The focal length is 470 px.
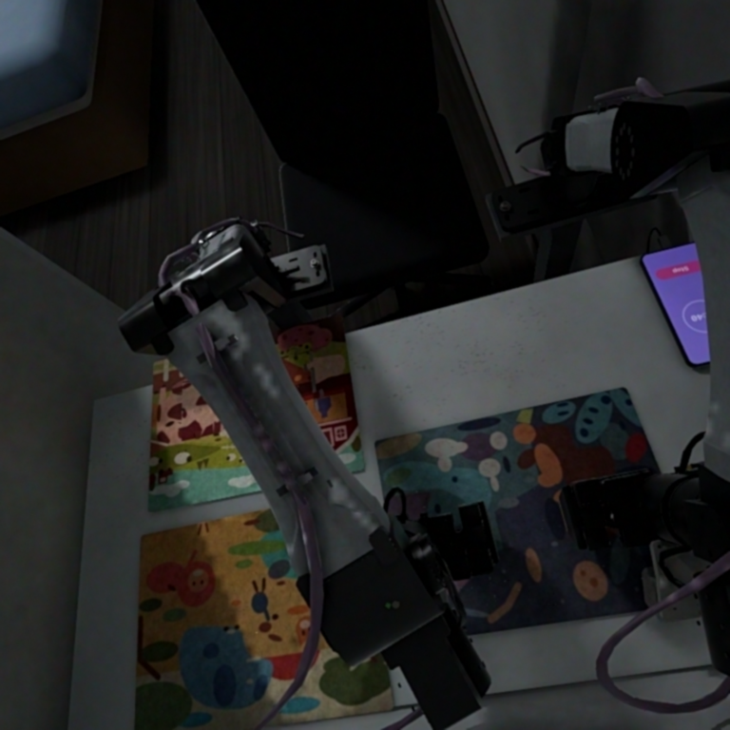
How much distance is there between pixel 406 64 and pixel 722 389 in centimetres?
105.2

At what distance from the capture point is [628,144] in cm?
31.6

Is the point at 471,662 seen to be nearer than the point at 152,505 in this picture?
Yes

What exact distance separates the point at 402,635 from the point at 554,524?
0.30 metres

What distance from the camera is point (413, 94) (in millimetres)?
1131

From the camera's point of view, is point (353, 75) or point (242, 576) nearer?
point (242, 576)

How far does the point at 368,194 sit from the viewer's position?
44.96 inches

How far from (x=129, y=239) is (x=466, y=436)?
185.1 cm

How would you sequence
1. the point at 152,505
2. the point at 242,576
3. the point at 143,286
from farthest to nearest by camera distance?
the point at 143,286 > the point at 152,505 > the point at 242,576

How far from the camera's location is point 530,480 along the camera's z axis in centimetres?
54.6

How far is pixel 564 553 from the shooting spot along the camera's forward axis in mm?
511

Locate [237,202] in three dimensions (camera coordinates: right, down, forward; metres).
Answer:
(-0.507, -0.643, 1.874)

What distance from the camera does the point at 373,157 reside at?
3.880 ft

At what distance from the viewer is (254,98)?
3.535 ft

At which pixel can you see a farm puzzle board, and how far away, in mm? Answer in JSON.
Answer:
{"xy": [205, 480], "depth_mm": 645}

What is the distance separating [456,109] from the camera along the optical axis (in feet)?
5.83

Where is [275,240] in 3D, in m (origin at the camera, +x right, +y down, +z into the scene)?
(-0.333, -0.460, 1.754)

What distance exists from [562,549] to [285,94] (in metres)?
1.07
